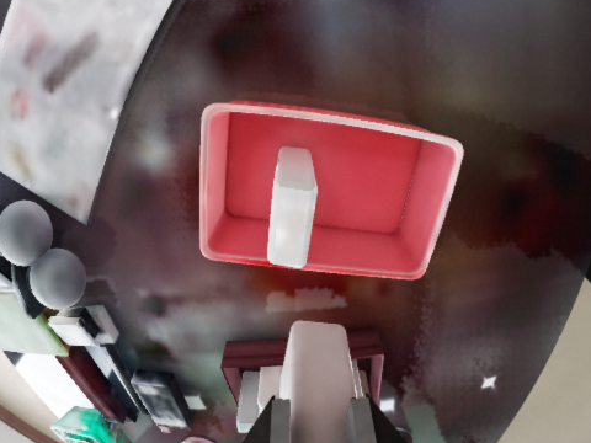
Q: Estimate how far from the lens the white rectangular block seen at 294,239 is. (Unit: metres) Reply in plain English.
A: Measured from the camera, the white rectangular block seen at 294,239 is 0.168 metres away.
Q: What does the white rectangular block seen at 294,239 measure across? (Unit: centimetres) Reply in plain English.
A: The white rectangular block seen at 294,239 measures 2.0 centimetres across.
